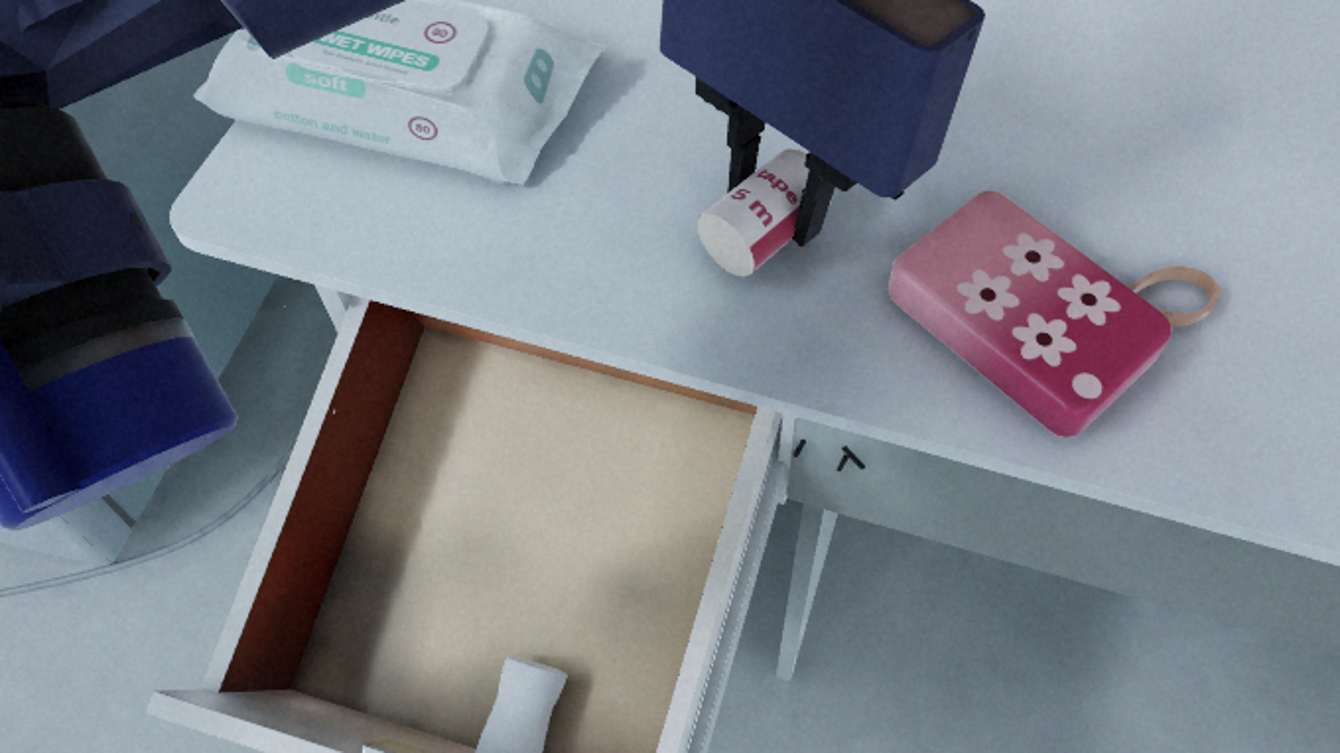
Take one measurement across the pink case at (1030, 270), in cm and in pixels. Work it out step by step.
Physical size ≈ 12.9 cm
Edge pixels: (958, 210), (1147, 368)
Size in the image = √((1147 - 958)² + (368 - 210)²) = 246 px
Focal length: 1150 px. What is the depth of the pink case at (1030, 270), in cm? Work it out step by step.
Depth = focal length × physical size / size in the image = 1150 × 12.9 / 246 = 60.3 cm
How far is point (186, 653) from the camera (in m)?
1.216
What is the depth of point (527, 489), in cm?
84.5
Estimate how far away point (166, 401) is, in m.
0.312
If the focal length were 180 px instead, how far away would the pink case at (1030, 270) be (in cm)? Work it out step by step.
Depth = focal length × physical size / size in the image = 180 × 12.9 / 246 = 9.4 cm
